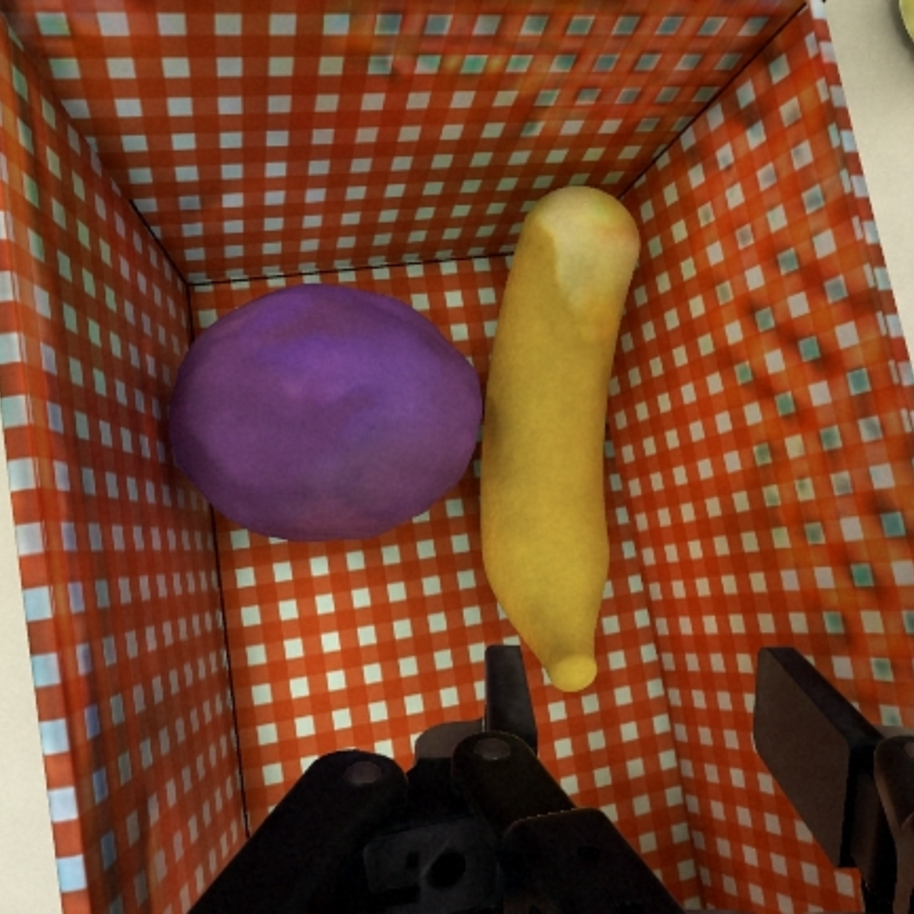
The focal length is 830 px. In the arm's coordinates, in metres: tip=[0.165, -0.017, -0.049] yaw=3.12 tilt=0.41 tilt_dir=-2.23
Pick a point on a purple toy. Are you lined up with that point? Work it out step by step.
Purple toy: at (354, 377)
Spot straight below the gripper: (566, 666)
Offset right in the picture: about -0.053 m
Offset up in the picture: about 0.066 m
Picture right, in the arm's axes = (cos(yaw), sin(yaw)) = (cos(3.12), sin(3.12)) = (-1.000, 0.022)
Picture up, in the arm's axes = (-sin(yaw), cos(yaw)) = (-0.022, -1.000)
Move = offset right * picture right + offset up * picture up = -0.053 * (-1.000, 0.022) + 0.066 * (-0.022, -1.000) = (0.052, -0.067) m
Goal = tip + move = (0.165, -0.017) + (0.052, -0.067) = (0.217, -0.084) m
Distance to move = sqrt(0.052^2 + (-0.067)^2) = 0.085 m
Lined up (within 0.02 m)? 0.085 >= 0.02, so no
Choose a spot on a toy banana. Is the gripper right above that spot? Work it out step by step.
Toy banana: at (538, 587)
Spot straight below the gripper: (566, 666)
Offset right in the picture: about -0.002 m
Offset up in the picture: about 0.019 m
Picture right, in the arm's axes = (cos(yaw), sin(yaw)) = (cos(3.12), sin(3.12)) = (-1.000, 0.022)
Picture up, in the arm's axes = (-sin(yaw), cos(yaw)) = (-0.022, -1.000)
Move = offset right * picture right + offset up * picture up = -0.002 * (-1.000, 0.022) + 0.019 * (-0.022, -1.000) = (0.002, -0.019) m
Goal = tip + move = (0.165, -0.017) + (0.002, -0.019) = (0.167, -0.036) m
Distance to move = sqrt(0.002^2 + (-0.019)^2) = 0.019 m
Lined up (within 0.02 m)? 0.019 < 0.02, so yes
